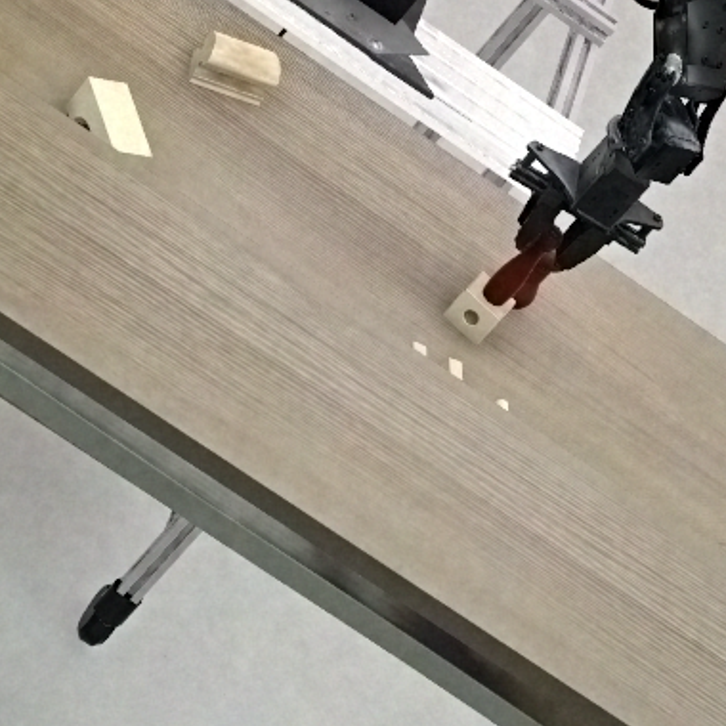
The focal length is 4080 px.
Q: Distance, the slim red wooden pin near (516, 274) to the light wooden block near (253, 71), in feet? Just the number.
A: 0.7
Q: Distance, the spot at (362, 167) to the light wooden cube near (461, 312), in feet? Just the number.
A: 0.4
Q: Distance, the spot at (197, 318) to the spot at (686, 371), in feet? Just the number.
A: 1.9
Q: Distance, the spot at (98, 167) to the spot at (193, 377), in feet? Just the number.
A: 0.5
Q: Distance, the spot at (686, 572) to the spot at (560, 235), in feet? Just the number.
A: 1.0
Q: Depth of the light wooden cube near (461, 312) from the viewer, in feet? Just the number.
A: 8.7
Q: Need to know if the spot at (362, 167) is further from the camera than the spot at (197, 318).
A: yes
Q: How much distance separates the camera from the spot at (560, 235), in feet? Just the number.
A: 8.5
